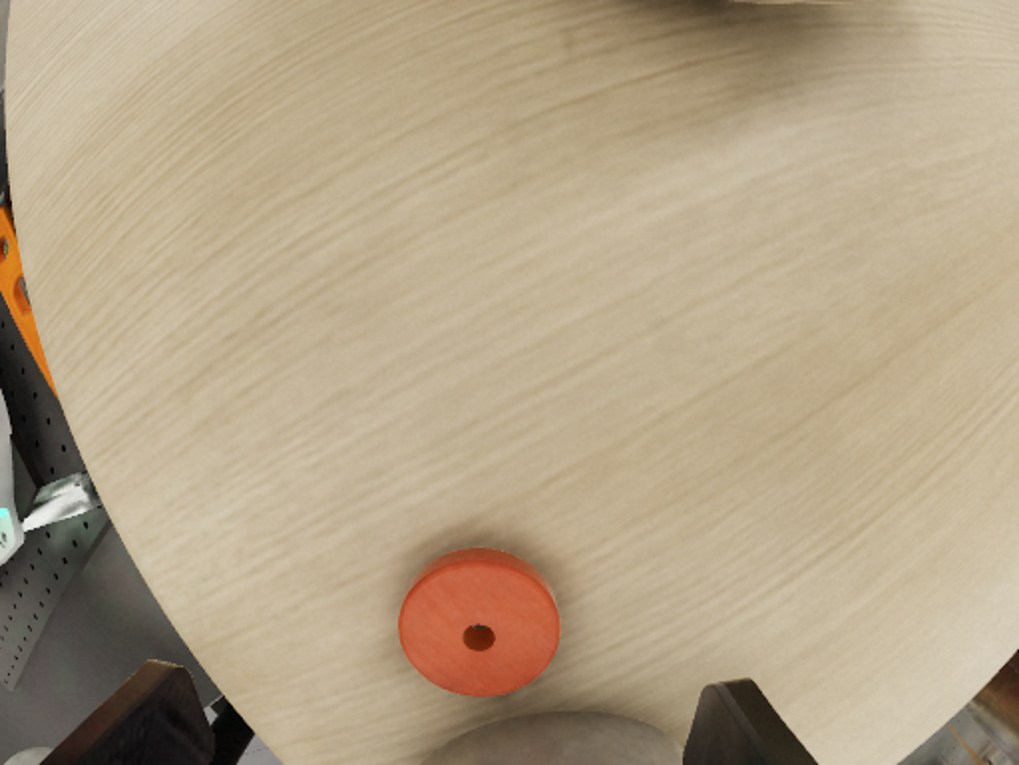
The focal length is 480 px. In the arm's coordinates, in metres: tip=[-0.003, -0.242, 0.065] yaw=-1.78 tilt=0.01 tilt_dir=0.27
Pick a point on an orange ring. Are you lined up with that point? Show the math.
Orange ring: at (468, 660)
Going straight down, the gripper lands at: (452, 623)
Error right in the picture ≈ 0.003 m
Error up in the picture ≈ -0.011 m
Picture right, in the arm's axes = (cos(yaw), sin(yaw)) = (cos(-1.78), sin(-1.78)) = (-0.208, -0.978)
Picture up, in the arm's axes = (-sin(yaw), cos(yaw)) = (0.978, -0.208)
Move = error right * picture right + error up * picture up = 0.003 * (-0.208, -0.978) + (-0.011) * (0.978, -0.208) = (-0.011, -0.001) m
Goal = tip + move = (-0.003, -0.242) + (-0.011, -0.001) = (-0.014, -0.243) m
Length of the move = sqrt((-0.011)^2 + (-0.001)^2) = 0.011 m
Lined up (within 0.02 m)? 0.011 < 0.02, so yes
